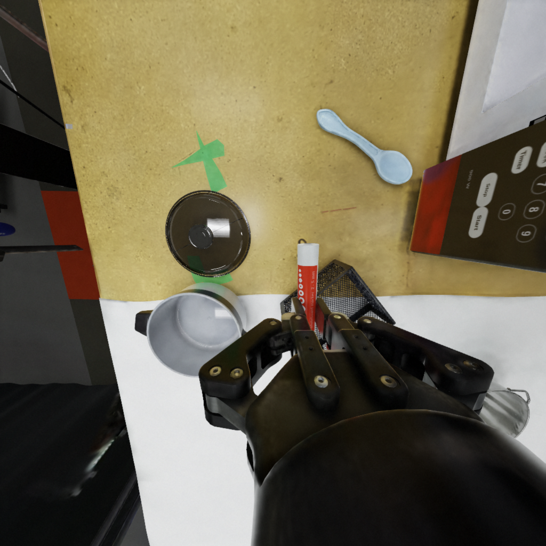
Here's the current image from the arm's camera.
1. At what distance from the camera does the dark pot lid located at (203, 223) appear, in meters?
0.238 meters.
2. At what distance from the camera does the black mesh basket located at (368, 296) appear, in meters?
0.247 meters.
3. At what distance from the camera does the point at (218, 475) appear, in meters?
0.374 meters.
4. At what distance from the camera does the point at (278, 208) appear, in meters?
0.252 meters.
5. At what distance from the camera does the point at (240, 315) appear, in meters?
0.249 meters.
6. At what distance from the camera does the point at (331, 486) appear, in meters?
0.031 meters.
